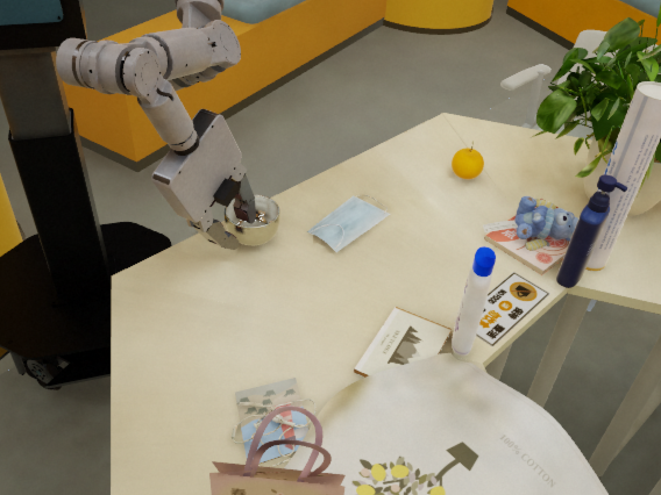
The light blue face mask located at (350,216) or the white bottle located at (469,320): which one is nearer the camera? Use a full sentence.
Answer:
Of the light blue face mask located at (350,216) and the white bottle located at (469,320), nearest the camera position is the white bottle.
What's the z-distance of the blue stuffed animal located at (535,222) from the camera? Use a full sentence.
Answer:
By my estimate, the blue stuffed animal located at (535,222) is 1326 millimetres from the camera.
Between point (336,257) and point (169,134), which is at greater depth? Use a full sentence.
Answer:
Depth comparison of point (336,257) and point (169,134): the farther is point (336,257).
What's the distance from my viewpoint to point (275,386)? Use a full sentence.
Answer:
Point (275,386) has a depth from the camera of 1062 millimetres.
Point (612,73) or point (154,473), which one's closer? Use a full sentence.
Answer:
For point (154,473) versus point (612,73), closer to the camera is point (154,473).
